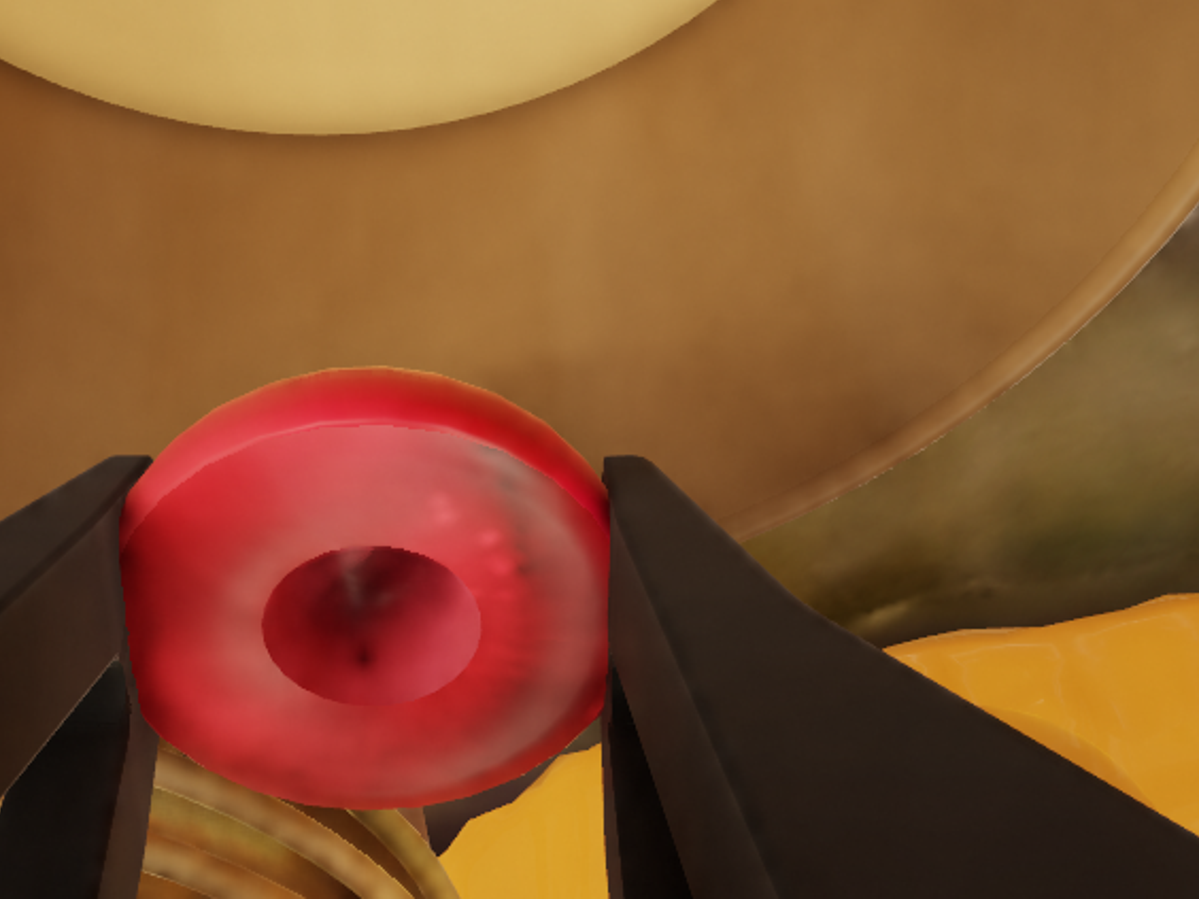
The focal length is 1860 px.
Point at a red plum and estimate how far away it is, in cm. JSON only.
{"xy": [307, 568], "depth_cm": 12.1}
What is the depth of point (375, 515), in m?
0.110
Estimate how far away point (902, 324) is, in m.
0.158
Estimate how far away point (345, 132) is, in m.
0.201
